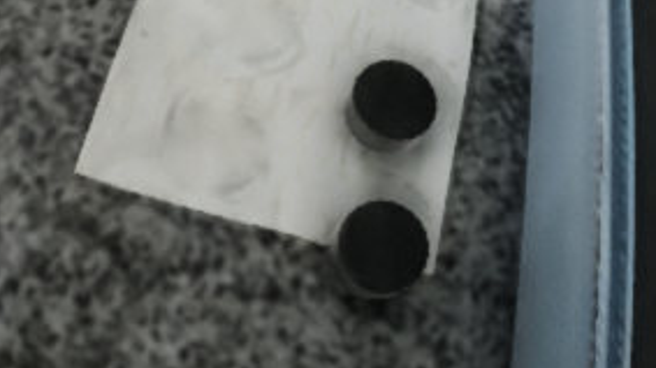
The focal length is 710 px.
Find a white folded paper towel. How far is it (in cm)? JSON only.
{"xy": [279, 15], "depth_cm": 21.3}
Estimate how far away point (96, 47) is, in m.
0.196
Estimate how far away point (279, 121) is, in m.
0.202
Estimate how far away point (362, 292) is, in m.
0.187
